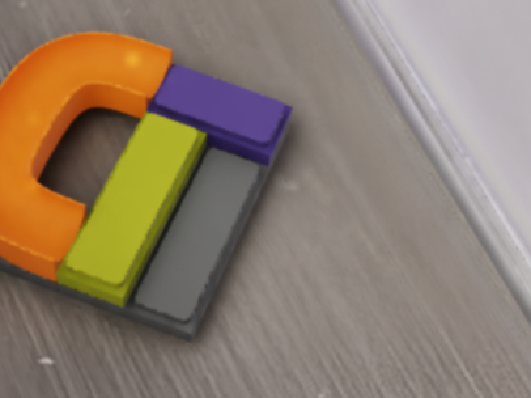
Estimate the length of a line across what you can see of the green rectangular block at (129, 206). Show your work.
Actual span ~ 3.3 cm
Opposite edges: (100, 192), (165, 225)
Apparent span = sqrt((165 - 100)**2 + (225 - 192)**2) = 73 px
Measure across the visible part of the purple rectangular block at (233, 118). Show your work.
Actual span ~ 6.4 cm
Opposite edges: (157, 91), (282, 136)
Apparent span = sqrt((282 - 157)**2 + (136 - 91)**2) = 133 px
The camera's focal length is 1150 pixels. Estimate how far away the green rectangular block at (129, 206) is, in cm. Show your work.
Distance = focal length * actual span / apparent span = 1150 * 3.3 / 73 = 52.0 cm
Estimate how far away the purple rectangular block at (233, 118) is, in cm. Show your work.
Distance = focal length * actual span / apparent span = 1150 * 6.4 / 133 = 55.3 cm
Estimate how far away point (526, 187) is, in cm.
57.5
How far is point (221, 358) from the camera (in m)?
0.510
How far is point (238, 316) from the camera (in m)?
0.522
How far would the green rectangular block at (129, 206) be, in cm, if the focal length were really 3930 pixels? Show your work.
Distance = focal length * actual span / apparent span = 3930 * 3.3 / 73 = 177.7 cm
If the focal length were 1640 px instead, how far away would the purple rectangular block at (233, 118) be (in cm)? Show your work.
Distance = focal length * actual span / apparent span = 1640 * 6.4 / 133 = 78.9 cm
